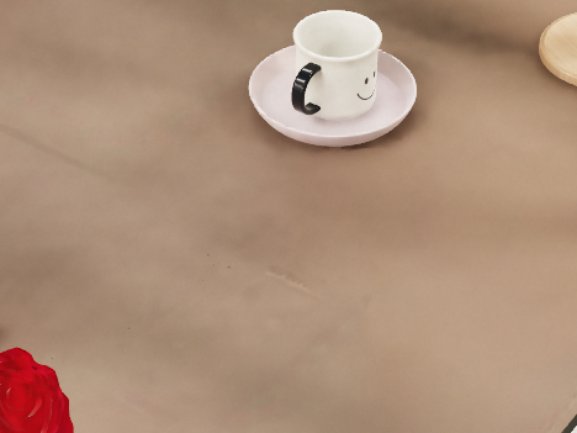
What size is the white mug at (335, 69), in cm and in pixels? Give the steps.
Real span ≈ 12.2 cm
Endpoints: (334, 119), (338, 9)
Apparent span = √((338 - 334)² + (119 - 9)²) = 110 px
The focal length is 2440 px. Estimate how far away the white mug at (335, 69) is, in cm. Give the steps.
Distance = focal length · real span / apparent span = 2440 · 12.2 / 110 = 270.6 cm
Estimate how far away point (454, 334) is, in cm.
237.6
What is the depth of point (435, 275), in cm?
244.8
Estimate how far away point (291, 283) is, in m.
2.435
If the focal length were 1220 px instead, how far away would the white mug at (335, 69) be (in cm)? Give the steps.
Distance = focal length · real span / apparent span = 1220 · 12.2 / 110 = 135.3 cm
